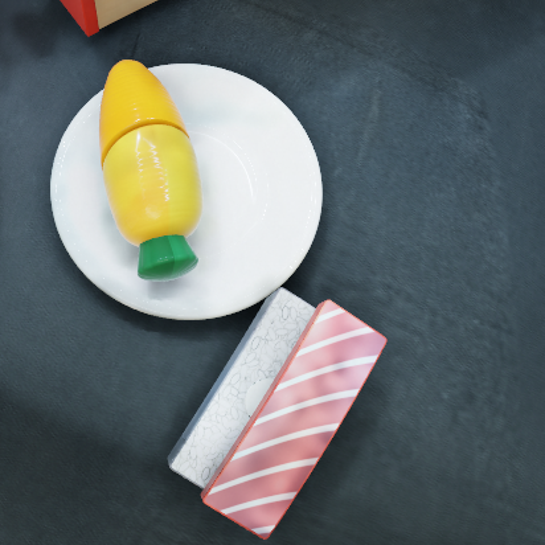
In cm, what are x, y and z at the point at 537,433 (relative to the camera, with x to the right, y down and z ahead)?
(11.8, 6.6, 23.6)

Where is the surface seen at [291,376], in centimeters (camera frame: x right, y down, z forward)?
(0.6, 3.2, 18.5)

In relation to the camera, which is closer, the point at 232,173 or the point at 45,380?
the point at 45,380

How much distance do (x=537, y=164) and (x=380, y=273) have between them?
102mm

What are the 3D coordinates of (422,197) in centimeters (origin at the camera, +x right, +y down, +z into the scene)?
(6.4, -3.1, 24.4)

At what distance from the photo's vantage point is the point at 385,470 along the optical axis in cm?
21.9

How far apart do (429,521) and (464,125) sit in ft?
0.551

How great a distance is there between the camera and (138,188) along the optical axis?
18.3cm

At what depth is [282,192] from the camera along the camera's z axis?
0.224 m

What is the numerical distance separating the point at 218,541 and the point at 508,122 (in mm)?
221

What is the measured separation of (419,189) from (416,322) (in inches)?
2.16

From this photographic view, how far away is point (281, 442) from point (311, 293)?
2.56 inches

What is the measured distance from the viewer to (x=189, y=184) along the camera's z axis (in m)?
0.190

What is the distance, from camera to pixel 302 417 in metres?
0.183

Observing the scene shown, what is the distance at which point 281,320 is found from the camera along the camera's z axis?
198mm

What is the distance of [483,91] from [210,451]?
0.202m

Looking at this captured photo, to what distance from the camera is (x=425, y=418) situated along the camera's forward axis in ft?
0.741

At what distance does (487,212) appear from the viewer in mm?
250

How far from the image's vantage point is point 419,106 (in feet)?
0.831
